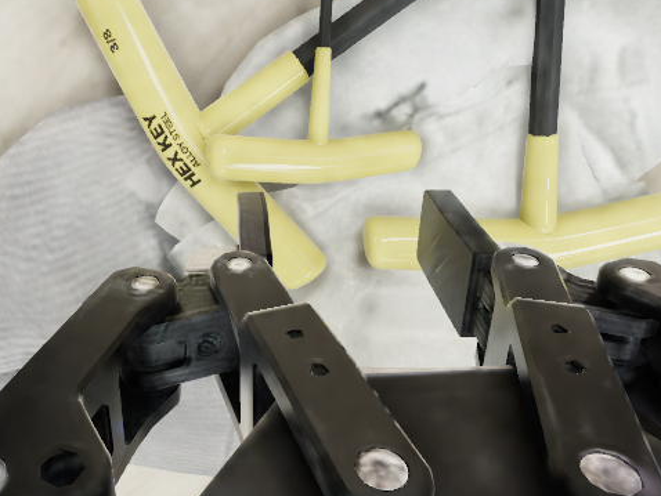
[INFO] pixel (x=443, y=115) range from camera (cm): 22.5
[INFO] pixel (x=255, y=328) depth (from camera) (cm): 9.7
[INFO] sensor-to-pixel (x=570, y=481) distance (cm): 7.7
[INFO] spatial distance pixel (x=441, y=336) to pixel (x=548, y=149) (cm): 8.2
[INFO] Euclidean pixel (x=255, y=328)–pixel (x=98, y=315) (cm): 2.9
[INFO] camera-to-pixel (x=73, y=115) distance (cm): 21.4
